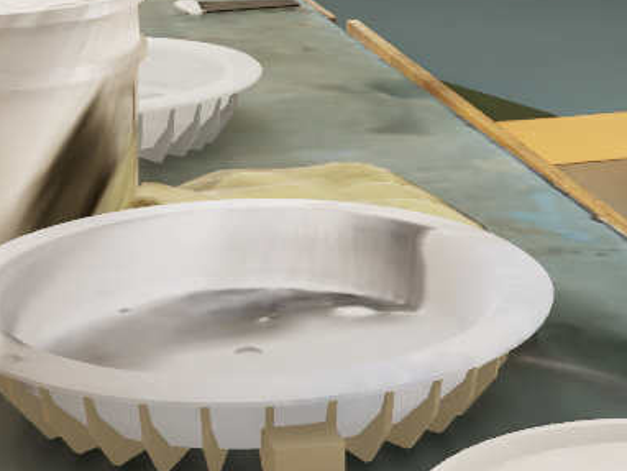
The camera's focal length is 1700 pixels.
Question: Depth estimate for the point at x=114, y=28, please. (in centimetres) Answer in a sentence.
Answer: The depth is 53.7 centimetres.

Question: Need depth of the white housing located at x=258, y=366 from the camera. (in centimetres) Tell me briefly.
Answer: Roughly 46.8 centimetres from the viewpoint.

Question: Find how much deeper the dark scraper located at x=233, y=5 is than the point at x=128, y=130 in this image. (in centimetres) Tell me briefly.
Answer: About 53.7 centimetres further away.

Question: Give me the range from the camera to the point at x=128, y=137. (in centimetres) Answer in a sentence.
Answer: That's 55.7 centimetres.

Question: Is the point at x=258, y=343 less than 70 centimetres from the camera?
Answer: yes

Question: does the point at x=128, y=412 sit further than 20 centimetres away from the lens
Answer: yes

